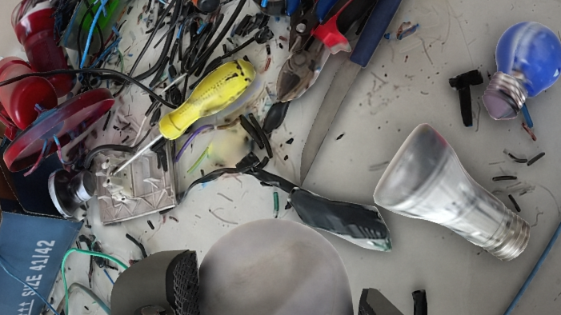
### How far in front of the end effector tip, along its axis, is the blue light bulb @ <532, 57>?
2.3 cm

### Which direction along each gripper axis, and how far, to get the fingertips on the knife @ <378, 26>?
Right: 6.4 cm, up: 14.6 cm and forward: 9.2 cm

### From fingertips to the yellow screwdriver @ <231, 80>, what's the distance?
16.0 cm

